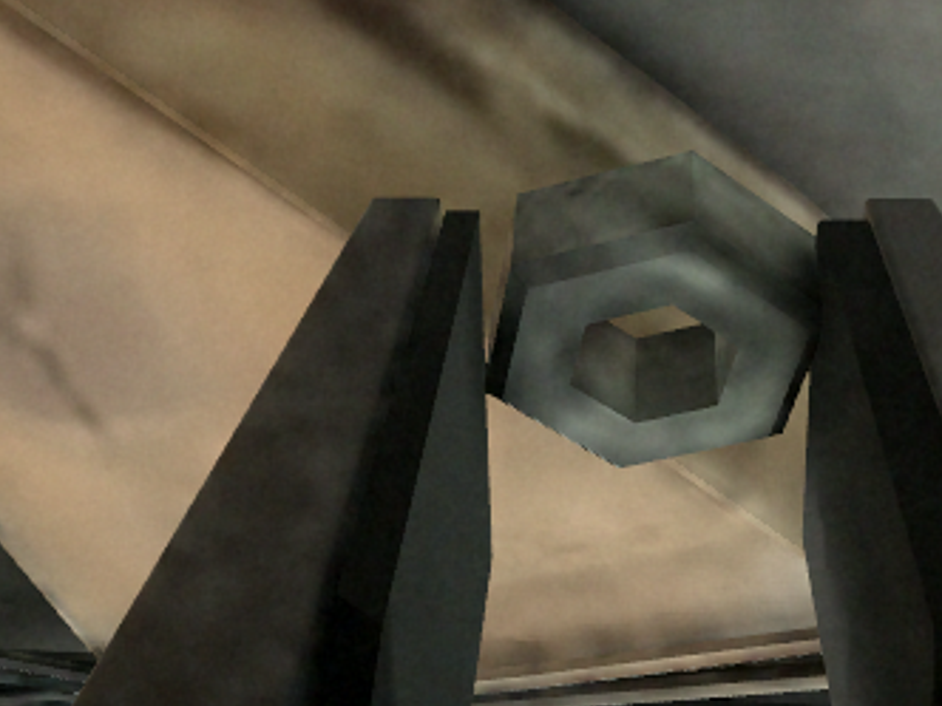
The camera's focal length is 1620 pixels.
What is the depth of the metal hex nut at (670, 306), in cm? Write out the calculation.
Actual span: about 2.0 cm
Edge pixels: (488, 344), (816, 276)
Apparent span = sqrt((816 - 488)^2 + (344 - 276)^2) = 335 px
Depth = focal length * actual span / apparent span = 1620 * 2.0 / 335 = 9.7 cm
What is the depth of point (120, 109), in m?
0.12
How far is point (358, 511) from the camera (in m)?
0.07
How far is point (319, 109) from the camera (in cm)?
12.7
